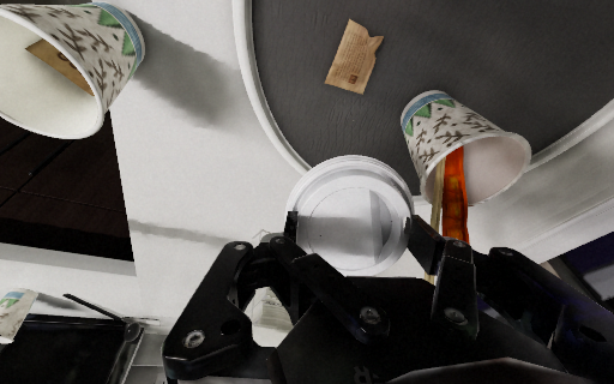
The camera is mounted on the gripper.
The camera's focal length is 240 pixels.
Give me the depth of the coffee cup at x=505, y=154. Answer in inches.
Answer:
8.8 in
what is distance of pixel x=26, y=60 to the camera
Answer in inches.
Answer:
7.8 in
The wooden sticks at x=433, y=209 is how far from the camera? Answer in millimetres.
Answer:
231 mm
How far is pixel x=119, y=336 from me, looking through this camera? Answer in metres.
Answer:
0.861 m
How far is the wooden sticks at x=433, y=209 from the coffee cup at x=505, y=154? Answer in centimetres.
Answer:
8.2 cm
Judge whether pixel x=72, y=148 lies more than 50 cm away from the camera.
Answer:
Yes
